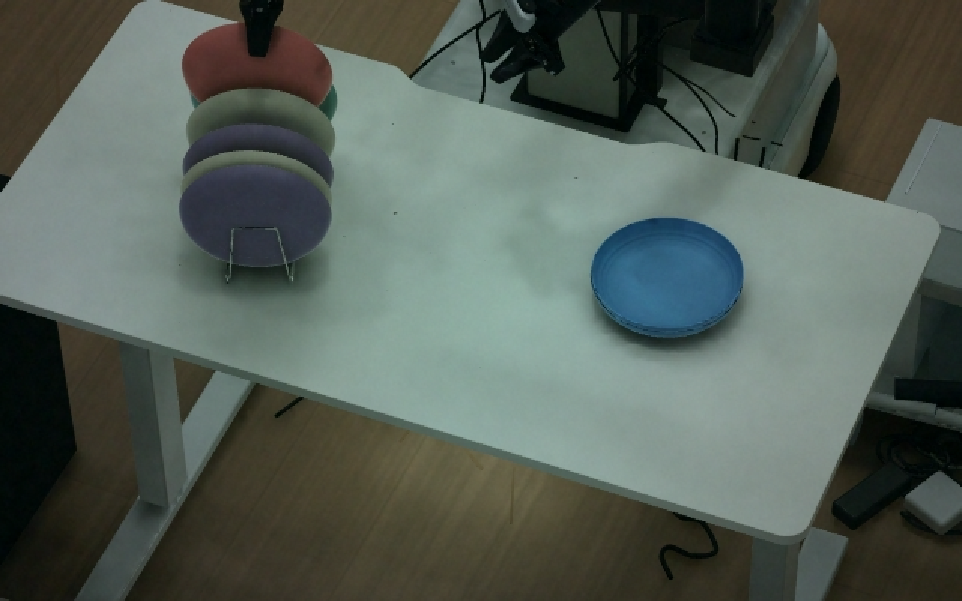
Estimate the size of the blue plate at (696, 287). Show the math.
True size ≈ 20.0 cm
Edge pixels: (591, 274), (744, 274)
Apparent size = 744 - 591 = 153 px
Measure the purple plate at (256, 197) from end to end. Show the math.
True size ≈ 19.7 cm
Edge pixels: (180, 216), (332, 216)
Apparent size = 332 - 180 = 152 px
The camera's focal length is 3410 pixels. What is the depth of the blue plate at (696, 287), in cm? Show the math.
Distance = focal length · true size / apparent size = 3410 · 20.0 / 153 = 445.8 cm
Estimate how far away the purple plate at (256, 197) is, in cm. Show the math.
Distance = focal length · true size / apparent size = 3410 · 19.7 / 152 = 442.0 cm
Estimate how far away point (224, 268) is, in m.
4.535
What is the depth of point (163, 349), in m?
4.448
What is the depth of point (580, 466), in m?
4.293
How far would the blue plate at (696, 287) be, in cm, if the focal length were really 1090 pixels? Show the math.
Distance = focal length · true size / apparent size = 1090 · 20.0 / 153 = 142.5 cm
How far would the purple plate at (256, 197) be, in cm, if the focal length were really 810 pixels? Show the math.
Distance = focal length · true size / apparent size = 810 · 19.7 / 152 = 105.0 cm
